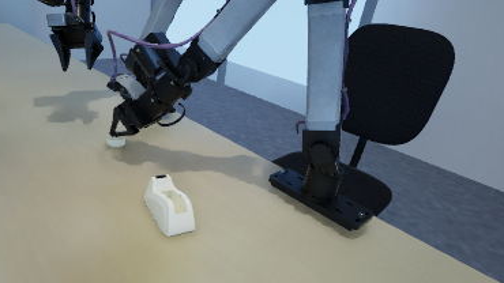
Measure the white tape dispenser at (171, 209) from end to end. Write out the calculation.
Physical span ≈ 12.1 cm
Edge pixels: (152, 176), (185, 233)
Apparent span = √((185 − 152)² + (233 − 176)²) = 66 px
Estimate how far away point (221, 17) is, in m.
0.556
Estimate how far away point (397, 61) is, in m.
1.267
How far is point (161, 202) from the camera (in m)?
0.558
